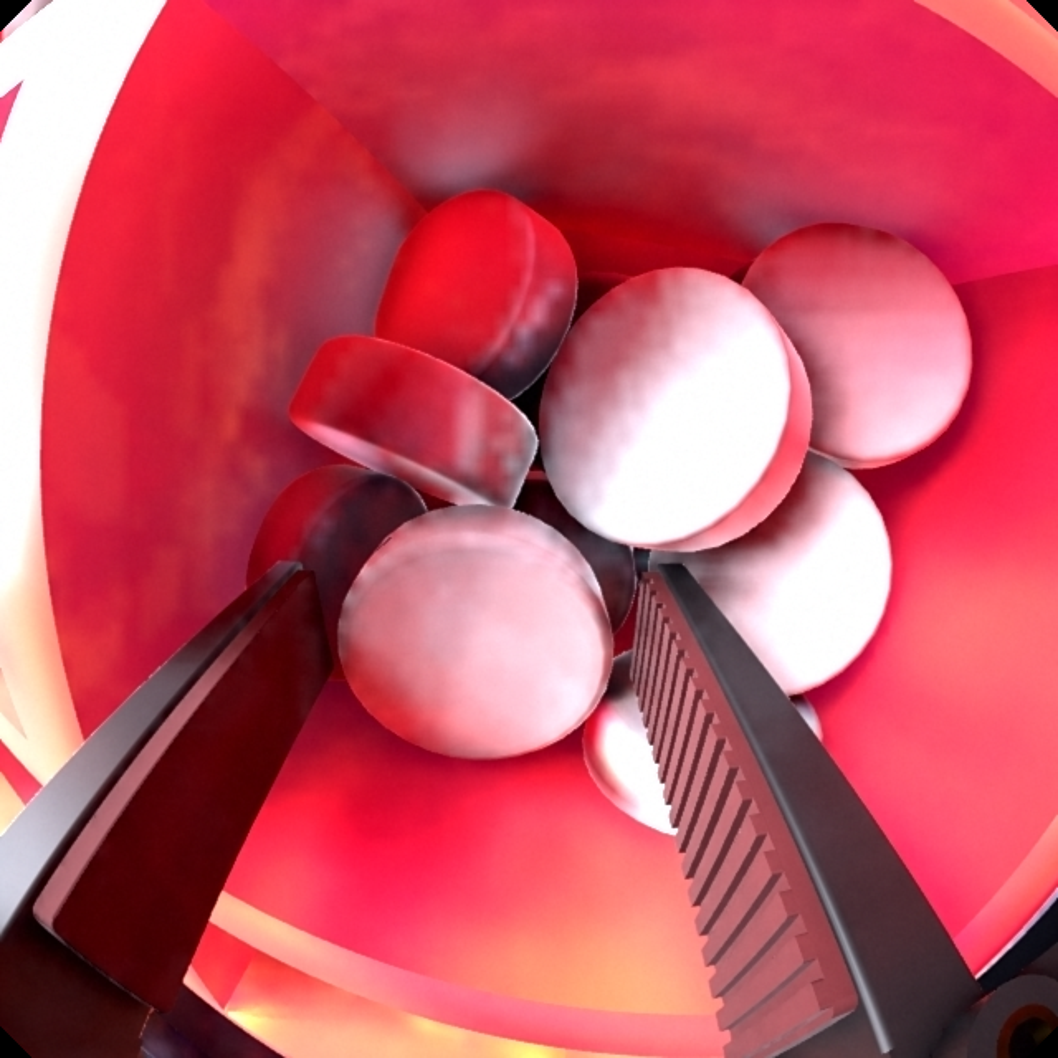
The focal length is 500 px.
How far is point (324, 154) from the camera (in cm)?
6.3
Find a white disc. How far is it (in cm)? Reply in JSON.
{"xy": [455, 670], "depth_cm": 8.3}
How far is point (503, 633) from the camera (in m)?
0.080
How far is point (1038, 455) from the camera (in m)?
0.051
